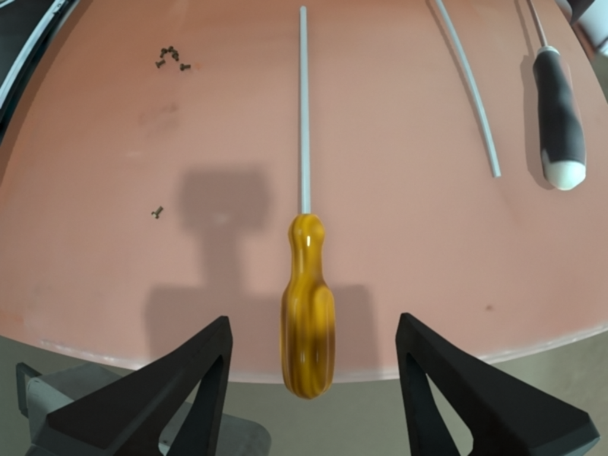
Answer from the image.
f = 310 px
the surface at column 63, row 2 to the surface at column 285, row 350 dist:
33 cm.
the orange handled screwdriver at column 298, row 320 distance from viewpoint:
12 cm.
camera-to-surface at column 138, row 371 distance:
6 cm.
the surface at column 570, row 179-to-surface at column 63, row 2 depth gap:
3 cm.
